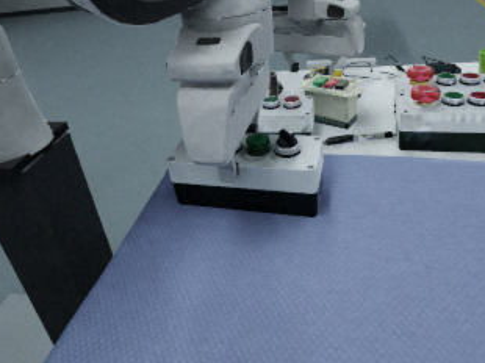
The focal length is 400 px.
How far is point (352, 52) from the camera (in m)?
0.750
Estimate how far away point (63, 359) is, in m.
0.330
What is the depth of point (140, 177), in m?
2.050
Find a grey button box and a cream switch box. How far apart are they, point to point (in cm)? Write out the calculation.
Grey button box: pixel (457, 127), depth: about 56.1 cm
Cream switch box: pixel (344, 97), depth: about 65.3 cm
Gap across the image: about 13.9 cm
Depth gap = 65.3 - 56.1 = 9.2 cm
Total distance = sqrt(gap across the image^2 + depth gap^2) = sqrt(13.9^2 + 9.2^2) = 16.7 cm
